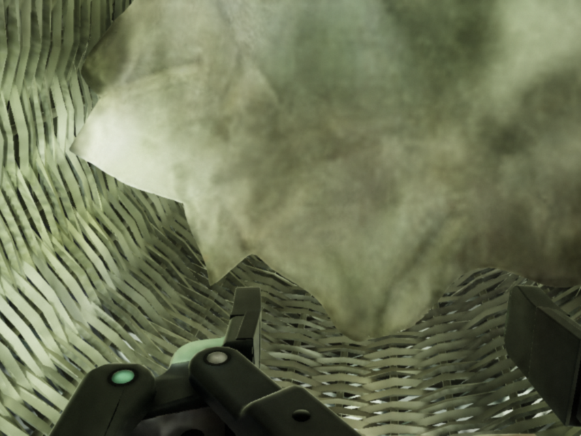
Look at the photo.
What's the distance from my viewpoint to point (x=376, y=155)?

I'd say 19.9cm.

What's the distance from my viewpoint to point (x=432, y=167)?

I'd say 19.8cm.

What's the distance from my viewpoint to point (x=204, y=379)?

I'd say 10.7cm.

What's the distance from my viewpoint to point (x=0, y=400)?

I'd say 18.2cm.

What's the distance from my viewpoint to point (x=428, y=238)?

I'd say 20.5cm.

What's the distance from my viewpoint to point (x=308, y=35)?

I'd say 17.6cm.

